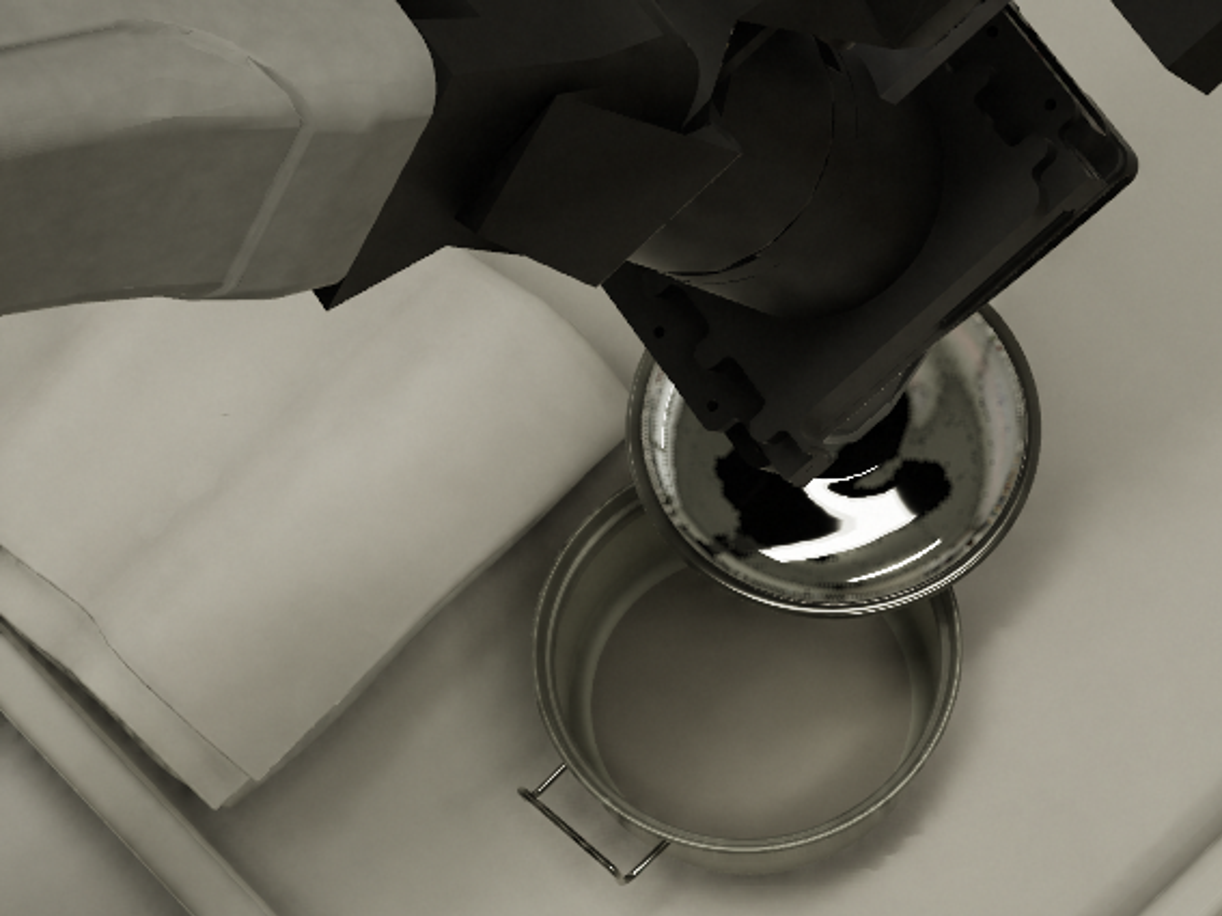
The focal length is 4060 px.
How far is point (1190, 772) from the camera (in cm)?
95.8
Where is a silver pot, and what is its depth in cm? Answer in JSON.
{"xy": [682, 751], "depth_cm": 96.5}
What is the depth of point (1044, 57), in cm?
82.1
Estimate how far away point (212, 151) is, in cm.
61.6
